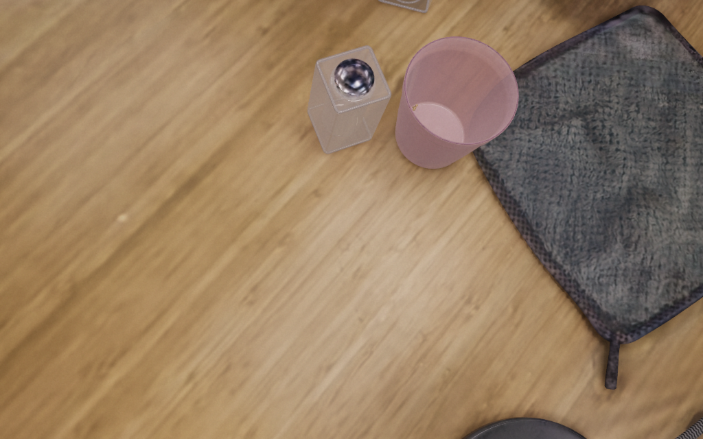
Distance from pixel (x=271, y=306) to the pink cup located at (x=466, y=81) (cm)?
21.0cm
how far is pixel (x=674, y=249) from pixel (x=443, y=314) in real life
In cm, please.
18.2cm
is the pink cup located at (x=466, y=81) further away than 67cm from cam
No
